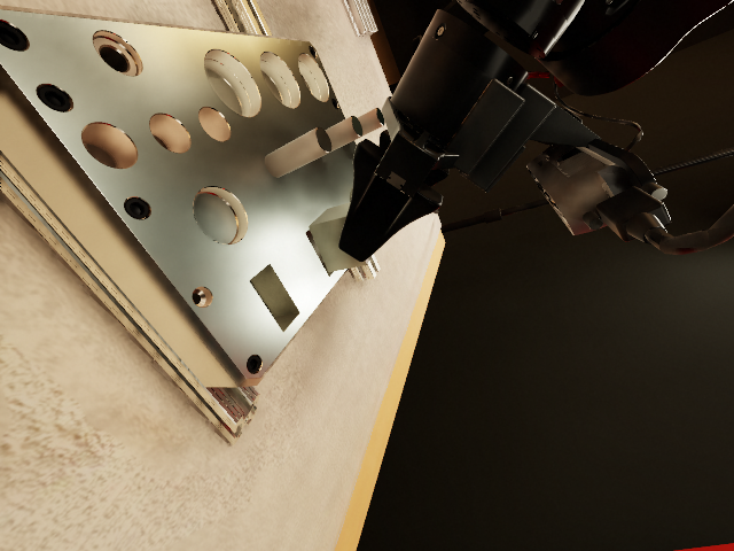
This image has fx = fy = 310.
Seen from the camera, which is farther off, the spot at pixel <590, 507> or the spot at pixel <592, 374>?
the spot at pixel <592, 374>

Give the depth of the spot at pixel <717, 435> relative to the camera. Use centimetres.
53.6 centimeters

How far off is the spot at pixel <294, 109> from whoever took this picture (centimetres)?
24.5 centimeters

How much distance separates the camera from the spot at pixel <728, 181> (centimetres)?
102.6 centimeters

How far from the spot at pixel <590, 507> is the spot at pixel <728, 181> (centimetres)?
117.9 centimeters

Looking at this photo, what's the depth of the spot at pixel <275, 158> (centimetres)?
20.2 centimeters

Next, the distance between the spot at pixel <717, 435> and the spot at pixel <294, 109>. Use centimetres.
82.5 centimeters

Give me the range from the camera to the spot at pixel <44, 66>. Use centimetres.
11.9 centimeters

